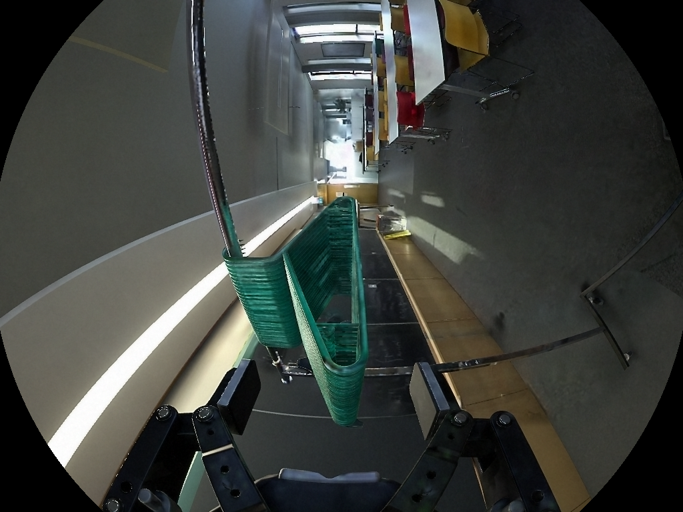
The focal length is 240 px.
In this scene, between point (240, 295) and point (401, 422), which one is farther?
point (401, 422)

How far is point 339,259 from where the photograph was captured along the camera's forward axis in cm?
57.3

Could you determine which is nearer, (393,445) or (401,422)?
(393,445)

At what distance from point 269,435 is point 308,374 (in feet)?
3.090

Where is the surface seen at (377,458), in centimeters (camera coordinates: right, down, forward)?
(19.7, 111.7, 98.9)

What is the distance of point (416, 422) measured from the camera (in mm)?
1204

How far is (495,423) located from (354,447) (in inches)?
56.62

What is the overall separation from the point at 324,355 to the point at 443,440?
6.99 inches

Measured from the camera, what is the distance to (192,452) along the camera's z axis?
0.065 m

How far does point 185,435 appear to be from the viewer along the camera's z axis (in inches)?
2.39

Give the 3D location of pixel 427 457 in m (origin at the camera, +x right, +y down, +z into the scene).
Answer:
(0.026, 0.061, 0.051)

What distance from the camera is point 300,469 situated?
92.3 centimetres

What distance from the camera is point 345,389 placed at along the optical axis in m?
0.241

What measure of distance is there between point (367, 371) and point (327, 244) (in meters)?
0.390

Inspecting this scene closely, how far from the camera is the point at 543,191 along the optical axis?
123.9cm

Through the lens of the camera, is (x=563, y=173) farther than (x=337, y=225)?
Yes

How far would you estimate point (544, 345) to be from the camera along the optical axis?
628mm
